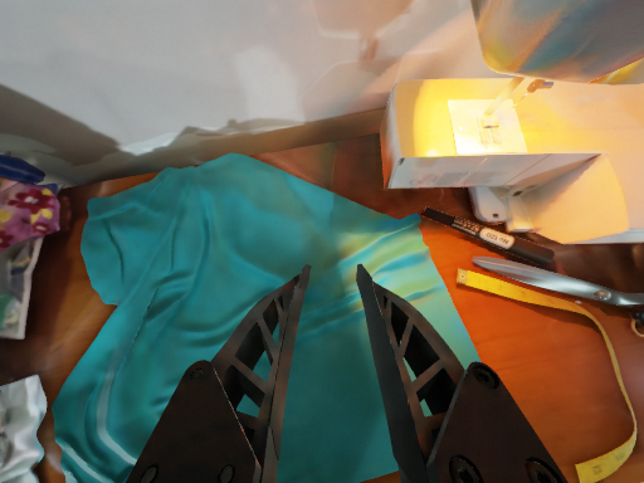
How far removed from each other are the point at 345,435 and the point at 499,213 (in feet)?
0.97

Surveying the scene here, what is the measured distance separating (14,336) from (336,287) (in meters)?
0.35

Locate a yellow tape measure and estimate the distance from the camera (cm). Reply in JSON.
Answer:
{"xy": [593, 466], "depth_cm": 19.2}

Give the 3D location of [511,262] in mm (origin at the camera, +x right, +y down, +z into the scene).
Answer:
(216, 24, 234)

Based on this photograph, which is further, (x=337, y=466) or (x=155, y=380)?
(x=155, y=380)

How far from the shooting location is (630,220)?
16.5cm

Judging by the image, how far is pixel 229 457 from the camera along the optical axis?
0.04m

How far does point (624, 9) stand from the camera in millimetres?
75

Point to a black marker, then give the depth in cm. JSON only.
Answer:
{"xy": [474, 230], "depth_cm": 23.8}

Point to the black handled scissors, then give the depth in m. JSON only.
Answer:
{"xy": [637, 308], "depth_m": 0.214}

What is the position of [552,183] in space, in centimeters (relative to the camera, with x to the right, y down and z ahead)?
(23.8, -6.0, 21.2)

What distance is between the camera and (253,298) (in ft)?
0.77

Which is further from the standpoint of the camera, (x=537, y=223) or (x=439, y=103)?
(x=537, y=223)

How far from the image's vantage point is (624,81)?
11.1cm

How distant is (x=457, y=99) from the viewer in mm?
190

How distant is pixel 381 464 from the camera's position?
196mm

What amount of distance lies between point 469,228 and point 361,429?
24.4 centimetres

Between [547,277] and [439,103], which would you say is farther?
[547,277]

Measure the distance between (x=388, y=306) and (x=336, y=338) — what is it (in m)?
0.16

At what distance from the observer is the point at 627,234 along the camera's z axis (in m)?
0.17
